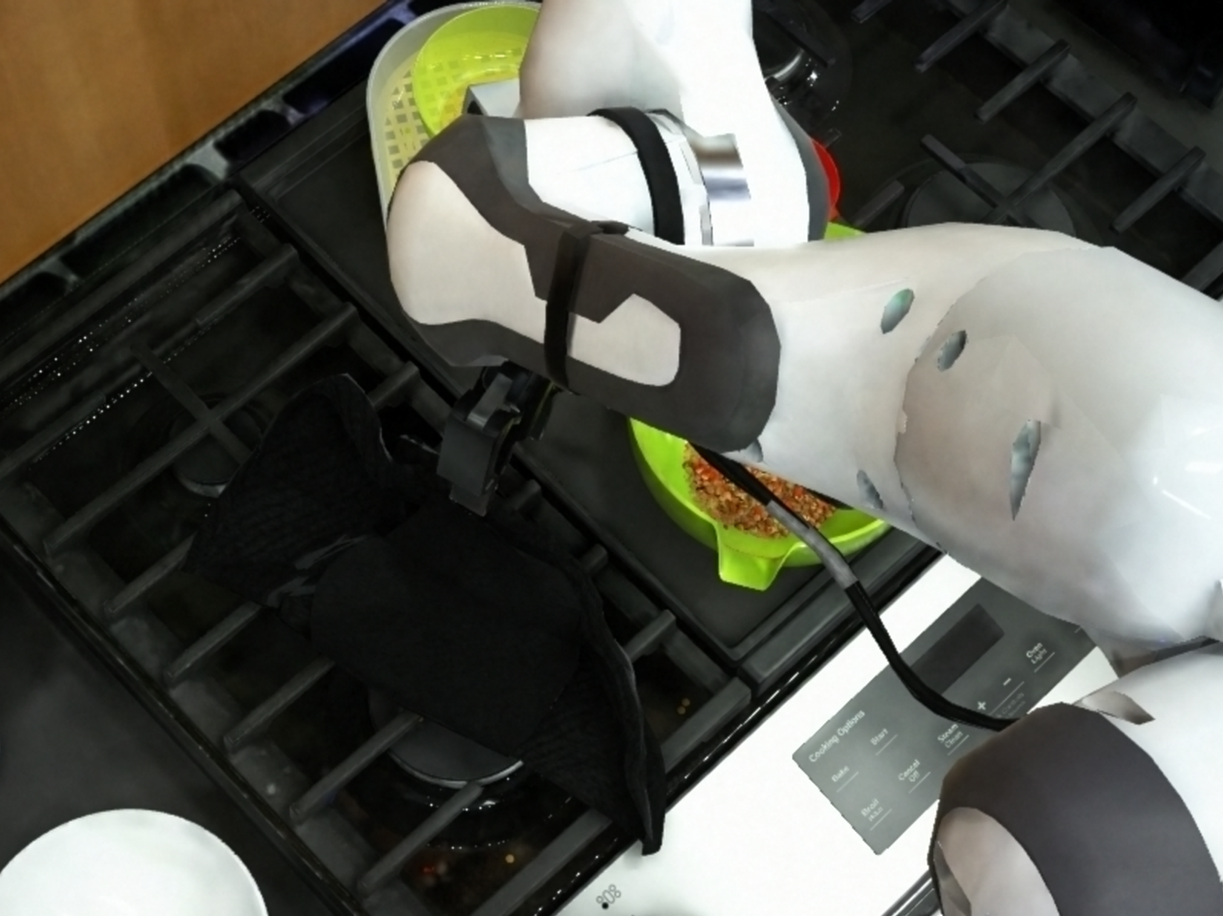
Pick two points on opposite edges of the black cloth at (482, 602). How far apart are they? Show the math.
Actual size ≈ 13.0 cm
Edges: (413, 713), (531, 524)
Size in the image = √((531 − 413)² + (713 − 524)²) = 223 px
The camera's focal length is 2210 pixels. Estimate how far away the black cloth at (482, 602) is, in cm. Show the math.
Depth = focal length × actual size ÷ size in the image = 2210 × 13.0 ÷ 223 = 128.8 cm
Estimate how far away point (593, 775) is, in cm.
127.2
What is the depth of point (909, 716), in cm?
133.5
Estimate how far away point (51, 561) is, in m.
1.354
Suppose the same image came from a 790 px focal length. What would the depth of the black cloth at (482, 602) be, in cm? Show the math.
Depth = focal length × actual size ÷ size in the image = 790 × 13.0 ÷ 223 = 46.1 cm
